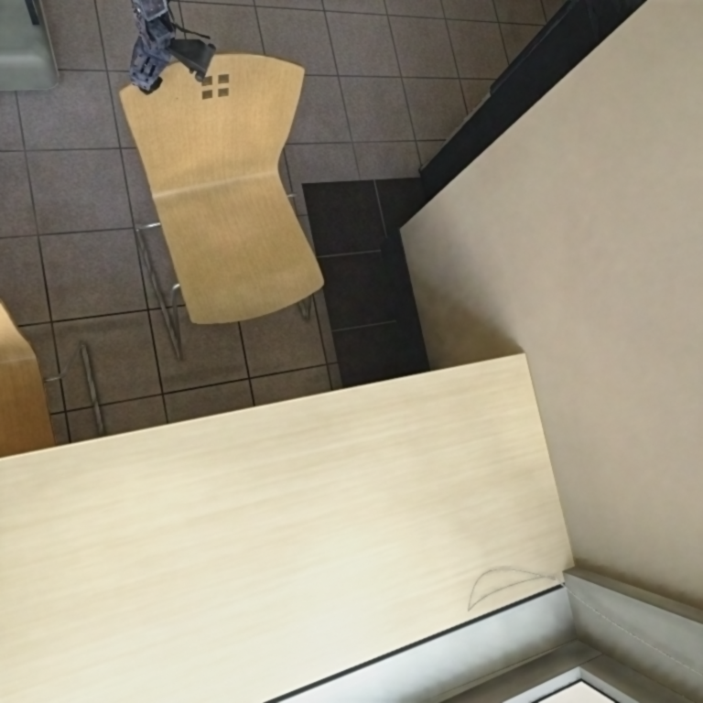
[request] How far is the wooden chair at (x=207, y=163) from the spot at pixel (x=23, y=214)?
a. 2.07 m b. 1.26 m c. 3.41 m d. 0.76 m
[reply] d
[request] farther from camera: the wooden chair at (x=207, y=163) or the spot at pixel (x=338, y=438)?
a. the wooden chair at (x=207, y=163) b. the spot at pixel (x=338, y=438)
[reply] a
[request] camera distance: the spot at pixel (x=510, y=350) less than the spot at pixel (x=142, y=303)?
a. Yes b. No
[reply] a
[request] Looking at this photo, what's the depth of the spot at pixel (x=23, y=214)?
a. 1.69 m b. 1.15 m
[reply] a
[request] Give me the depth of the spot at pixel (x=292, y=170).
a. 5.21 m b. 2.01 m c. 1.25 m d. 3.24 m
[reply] b
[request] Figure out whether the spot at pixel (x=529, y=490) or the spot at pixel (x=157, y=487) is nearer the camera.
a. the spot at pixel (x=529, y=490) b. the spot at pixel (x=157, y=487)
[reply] b
